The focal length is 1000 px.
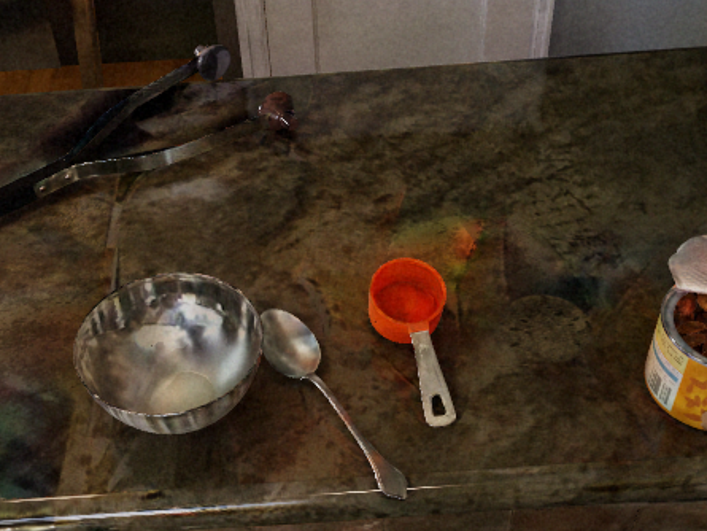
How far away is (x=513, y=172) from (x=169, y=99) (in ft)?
1.08

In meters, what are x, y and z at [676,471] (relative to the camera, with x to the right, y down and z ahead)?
(0.203, 0.130, 0.638)

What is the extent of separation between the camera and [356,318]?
733mm

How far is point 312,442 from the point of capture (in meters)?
0.66

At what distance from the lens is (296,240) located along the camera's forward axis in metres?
0.80

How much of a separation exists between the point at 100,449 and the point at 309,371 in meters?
0.15

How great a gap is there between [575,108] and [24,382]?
0.53 metres

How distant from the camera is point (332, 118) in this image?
90.9cm

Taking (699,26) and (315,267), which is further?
(699,26)

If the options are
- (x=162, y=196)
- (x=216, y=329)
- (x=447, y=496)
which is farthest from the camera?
(x=162, y=196)

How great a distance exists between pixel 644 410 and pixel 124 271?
1.300 feet

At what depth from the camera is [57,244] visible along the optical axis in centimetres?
80.0

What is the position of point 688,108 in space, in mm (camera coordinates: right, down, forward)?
(296, -138, 903)

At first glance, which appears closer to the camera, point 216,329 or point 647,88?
point 216,329

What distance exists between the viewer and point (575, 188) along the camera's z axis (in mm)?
831

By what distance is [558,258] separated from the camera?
0.77 meters

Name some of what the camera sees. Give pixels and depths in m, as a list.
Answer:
- opened tin can [695,379]: 0.627 m
- steel mixing bowl [200,360]: 0.699 m
- silver spoon [291,337]: 0.712 m
- red measuring cup [420,304]: 0.727 m

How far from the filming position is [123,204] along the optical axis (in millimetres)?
832
